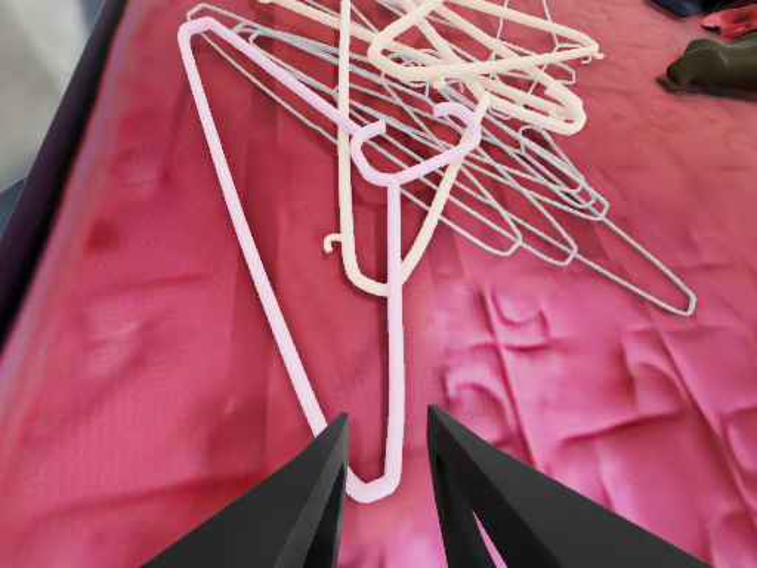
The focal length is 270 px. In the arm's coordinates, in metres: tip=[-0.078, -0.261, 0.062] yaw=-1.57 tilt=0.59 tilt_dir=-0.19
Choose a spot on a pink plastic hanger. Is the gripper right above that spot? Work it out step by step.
Pink plastic hanger: pixel (259, 277)
Going straight down, the gripper lands at: (367, 409)
Offset right in the picture ≈ -0.072 m
Offset up in the picture ≈ 0.080 m
Picture right, in the arm's axes = (cos(yaw), sin(yaw)) = (cos(-1.57), sin(-1.57)) = (0.001, -1.000)
Picture up, in the arm's axes = (-sin(yaw), cos(yaw)) = (1.000, 0.001)
Move = offset right × picture right + offset up × picture up = -0.072 × (0.001, -1.000) + 0.080 × (1.000, 0.001) = (0.080, 0.072) m
New position = tip + move = (-0.078, -0.261) + (0.080, 0.072) = (0.002, -0.189) m
Distance to move = √(0.080² + 0.072²) = 0.108 m
Lined up (within 0.02 m)? 0.108 ≥ 0.02, so no
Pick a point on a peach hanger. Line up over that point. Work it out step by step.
Peach hanger: pixel (516, 62)
Going straight down, the gripper lands at: (367, 409)
Offset right in the picture ≈ 0.139 m
Offset up in the picture ≈ 0.307 m
Picture right, in the arm's axes = (cos(yaw), sin(yaw)) = (cos(-1.57), sin(-1.57)) = (0.001, -1.000)
Picture up, in the arm's axes = (-sin(yaw), cos(yaw)) = (1.000, 0.001)
Move = offset right × picture right + offset up × picture up = 0.139 × (0.001, -1.000) + 0.307 × (1.000, 0.001) = (0.307, -0.139) m
New position = tip + move = (-0.078, -0.261) + (0.307, -0.139) = (0.229, -0.400) m
Distance to move = √(0.307² + (-0.139)²) = 0.337 m
Lined up before the move (within 0.02 m)? 0.337 ≥ 0.02, so no
